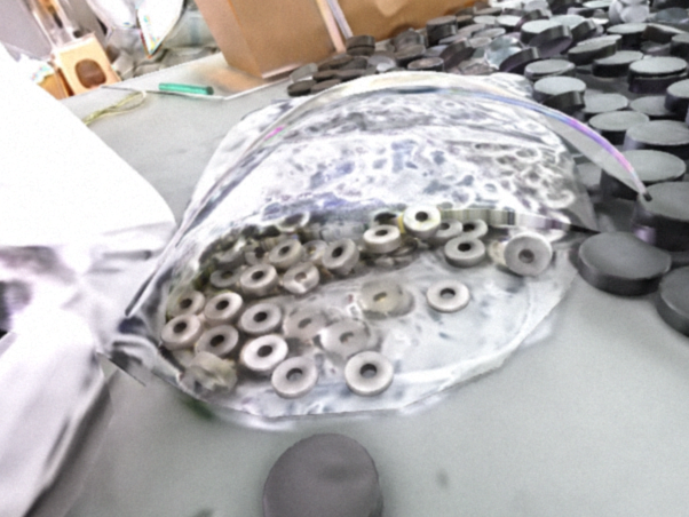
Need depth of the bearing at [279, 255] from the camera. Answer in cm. 23.2cm.
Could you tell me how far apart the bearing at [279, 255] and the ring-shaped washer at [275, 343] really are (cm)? 5.8cm.
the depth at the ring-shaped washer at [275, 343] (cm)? 18.8cm.
